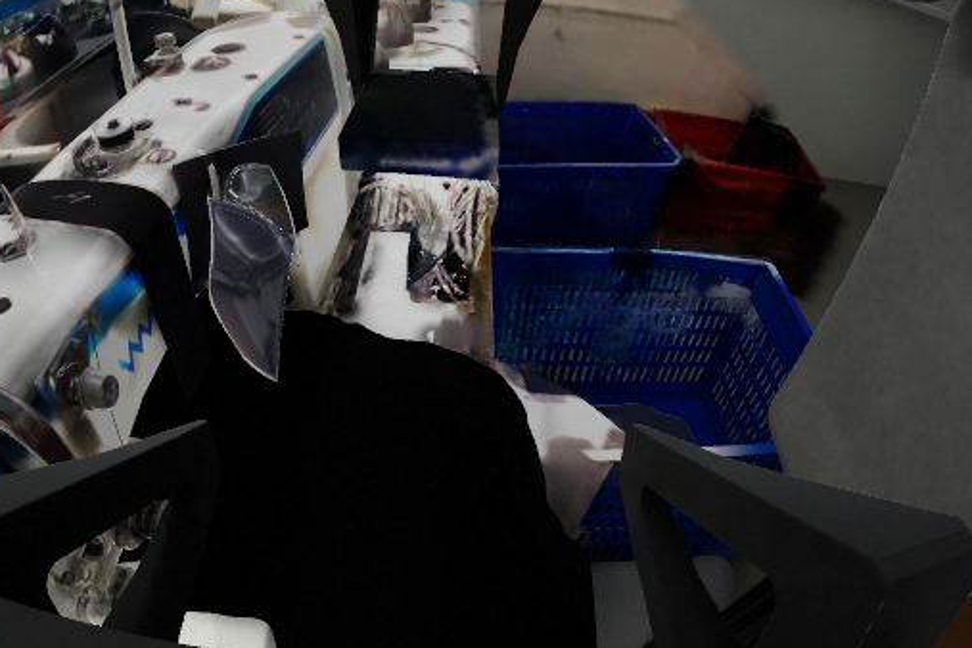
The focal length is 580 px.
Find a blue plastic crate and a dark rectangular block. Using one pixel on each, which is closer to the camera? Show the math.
Blue plastic crate: pixel (721, 275), depth ≈ 108.4 cm
Dark rectangular block: pixel (384, 133), depth ≈ 20.7 cm
Comparison: 20.7 < 108.4
Closer: dark rectangular block
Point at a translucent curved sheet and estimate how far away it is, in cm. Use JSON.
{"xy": [255, 315], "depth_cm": 27.3}
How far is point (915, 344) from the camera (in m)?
0.19
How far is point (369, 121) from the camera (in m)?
0.21
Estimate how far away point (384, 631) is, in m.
0.28
